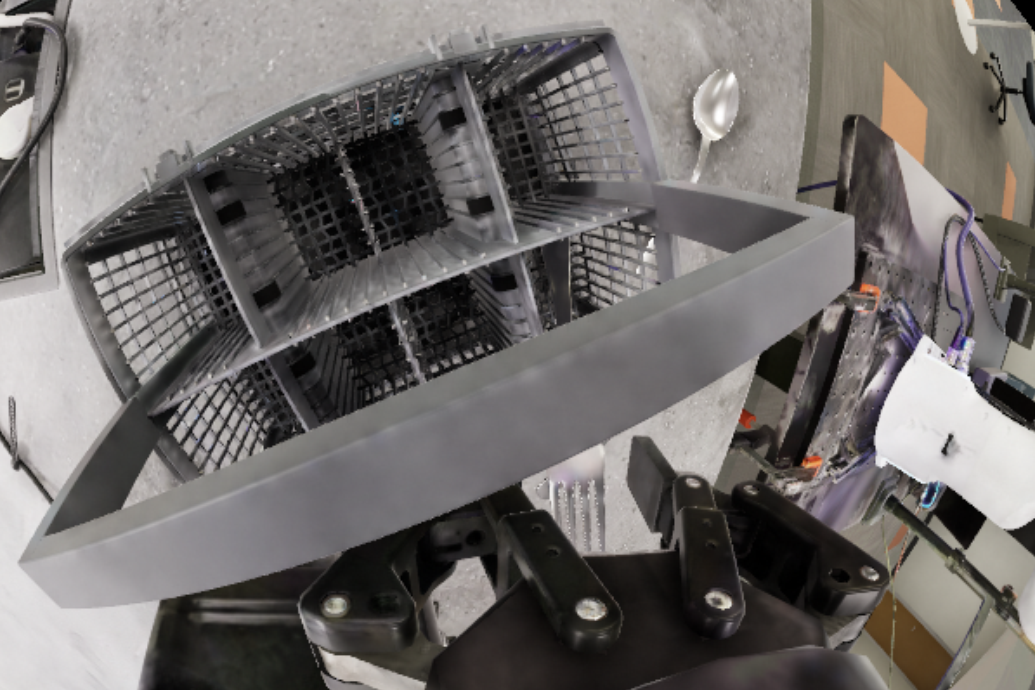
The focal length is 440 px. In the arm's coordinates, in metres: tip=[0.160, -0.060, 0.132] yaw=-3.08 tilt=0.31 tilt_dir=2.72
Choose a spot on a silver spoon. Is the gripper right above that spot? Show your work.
Silver spoon: at (723, 104)
Going straight down, the gripper lands at: (490, 342)
Error right in the image ≈ 0.167 m
Error up in the image ≈ 0.182 m
Image right, in the arm's axes = (cos(yaw), sin(yaw)) = (cos(-3.08), sin(-3.08)) = (-0.998, -0.062)
Image up, in the arm's axes = (-sin(yaw), cos(yaw)) = (0.062, -0.998)
Move = error right × image right + error up × image up = 0.167 × (-0.998, -0.062) + 0.182 × (0.062, -0.998) = (-0.155, -0.192) m
New position = tip + move = (0.160, -0.060) + (-0.155, -0.192) = (0.005, -0.252) m
Distance to move = √((-0.155)² + (-0.192)²) = 0.247 m
Lined up (within 0.02 m)? 0.247 ≥ 0.02, so no
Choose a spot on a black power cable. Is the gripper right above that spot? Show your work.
Black power cable: at (14, 462)
Going straight down, the gripper lands at: (490, 342)
Error right in the image ≈ -0.404 m
Error up in the image ≈ -0.049 m
Image right, in the arm's axes = (cos(yaw), sin(yaw)) = (cos(-3.08), sin(-3.08)) = (-0.998, -0.062)
Image up, in the arm's axes = (-sin(yaw), cos(yaw)) = (0.062, -0.998)
Move = error right × image right + error up × image up = -0.404 × (-0.998, -0.062) + (-0.049) × (0.062, -0.998) = (0.400, 0.074) m
New position = tip + move = (0.160, -0.060) + (0.400, 0.074) = (0.560, 0.014) m
Distance to move = √(0.400² + 0.074²) = 0.407 m
Lined up (within 0.02 m)? 0.407 ≥ 0.02, so no
